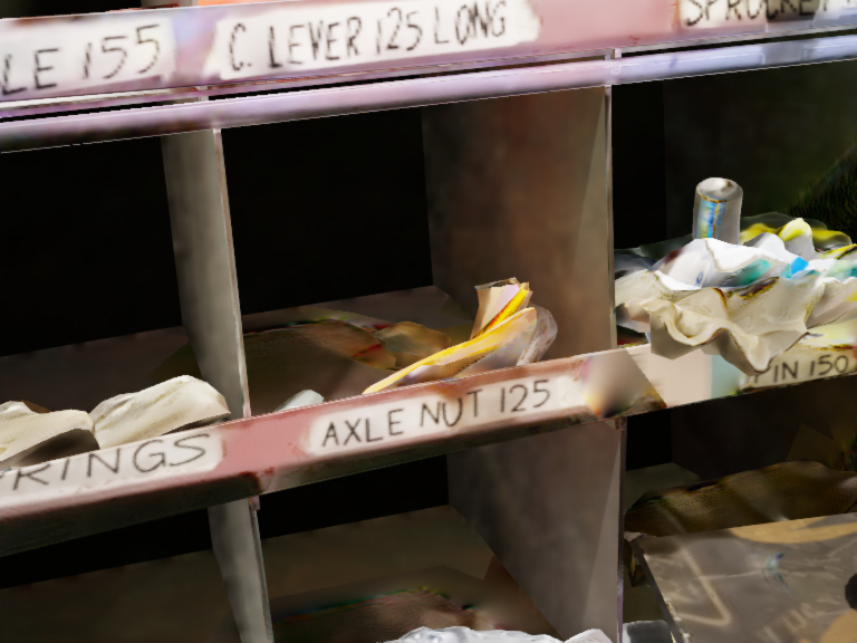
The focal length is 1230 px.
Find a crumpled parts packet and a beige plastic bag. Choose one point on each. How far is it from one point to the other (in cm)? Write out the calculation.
Crumpled parts packet: at (771, 258), depth ≈ 72.2 cm
Beige plastic bag: at (764, 315), depth ≈ 74.0 cm
Gap in the image plane ≈ 3.3 cm
Depth gap = 74.0 − 72.2 = 1.8 cm
Distance = √(gap in the image plane² + depth gap²) = √(3.3² + 1.8²) = 3.8 cm
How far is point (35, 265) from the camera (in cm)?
103.6
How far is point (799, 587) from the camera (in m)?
0.74
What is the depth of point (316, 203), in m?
1.09
